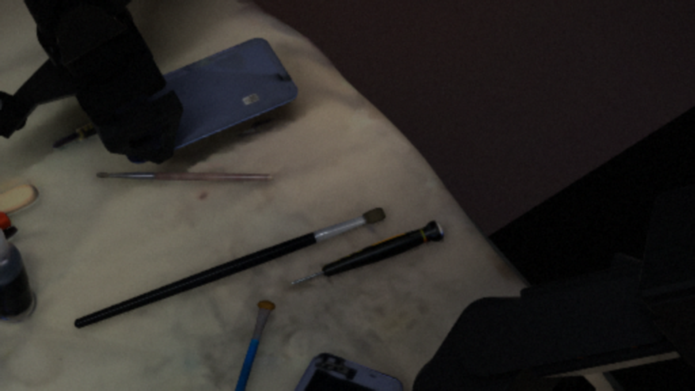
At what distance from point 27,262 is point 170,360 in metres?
0.16

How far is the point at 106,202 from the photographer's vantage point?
1.92m

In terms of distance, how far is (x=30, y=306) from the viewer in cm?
184.7

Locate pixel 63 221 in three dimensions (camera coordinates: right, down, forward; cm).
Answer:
(-23.6, 2.2, 190.6)

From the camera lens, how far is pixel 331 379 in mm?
1790

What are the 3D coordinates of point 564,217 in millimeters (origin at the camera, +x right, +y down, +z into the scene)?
(234, 24, 2483)

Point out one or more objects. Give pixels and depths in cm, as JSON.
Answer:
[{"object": "black handled brush", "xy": [369, 219], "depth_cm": 187.7}, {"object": "blue handled brush", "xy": [262, 319], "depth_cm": 182.5}, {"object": "yellow black screwdriver", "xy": [382, 249], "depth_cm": 185.0}]

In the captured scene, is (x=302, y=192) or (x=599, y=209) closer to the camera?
(x=302, y=192)

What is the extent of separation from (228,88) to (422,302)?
239 millimetres

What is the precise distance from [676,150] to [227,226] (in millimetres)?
791

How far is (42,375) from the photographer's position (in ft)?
5.95

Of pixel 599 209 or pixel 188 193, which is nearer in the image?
pixel 188 193

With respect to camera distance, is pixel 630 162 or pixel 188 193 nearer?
pixel 188 193

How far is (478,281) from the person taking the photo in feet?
6.05

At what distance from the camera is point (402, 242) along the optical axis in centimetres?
185.2

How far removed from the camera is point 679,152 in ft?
8.29

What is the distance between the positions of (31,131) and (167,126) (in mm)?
213

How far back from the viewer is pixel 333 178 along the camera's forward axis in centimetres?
191.6
